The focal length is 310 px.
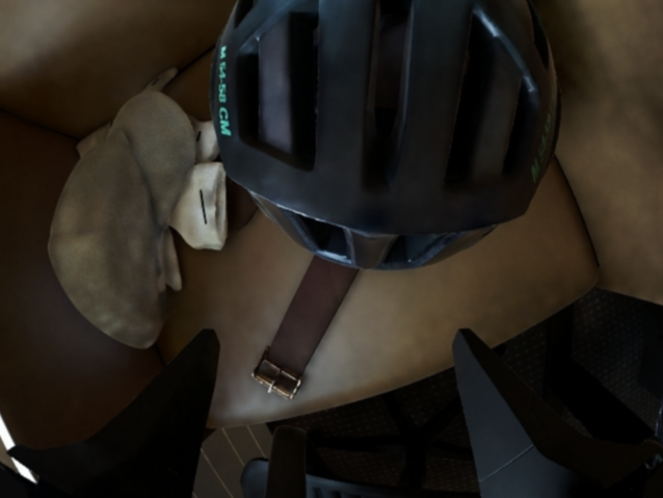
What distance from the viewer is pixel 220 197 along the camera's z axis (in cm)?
27.3

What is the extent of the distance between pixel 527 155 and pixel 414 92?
60 millimetres

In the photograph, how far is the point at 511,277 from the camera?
246mm

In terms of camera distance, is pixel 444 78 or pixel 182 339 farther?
pixel 182 339

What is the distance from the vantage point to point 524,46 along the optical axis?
0.100m

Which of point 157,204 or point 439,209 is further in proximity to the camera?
point 157,204

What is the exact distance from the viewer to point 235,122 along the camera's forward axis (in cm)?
12.6

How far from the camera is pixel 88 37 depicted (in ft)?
0.700

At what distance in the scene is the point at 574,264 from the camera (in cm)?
24.3

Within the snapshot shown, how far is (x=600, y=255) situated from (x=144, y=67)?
606 millimetres

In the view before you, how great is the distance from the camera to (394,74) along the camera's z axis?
26.3cm

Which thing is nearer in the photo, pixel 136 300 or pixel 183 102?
pixel 136 300

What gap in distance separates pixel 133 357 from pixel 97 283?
0.509 feet

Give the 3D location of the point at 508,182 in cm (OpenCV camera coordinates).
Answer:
(7.6, -2.8, 11.3)

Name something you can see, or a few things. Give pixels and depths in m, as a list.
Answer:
- bicycle helmet (474, 178): 0.113 m
- greyish cloth (171, 262): 0.310 m
- grey cap (115, 276): 0.234 m
- belt (307, 303): 0.272 m

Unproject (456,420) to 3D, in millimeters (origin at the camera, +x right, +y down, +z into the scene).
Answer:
(350, 479, 712)

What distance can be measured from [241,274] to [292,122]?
20.3cm

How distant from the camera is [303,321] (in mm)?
275
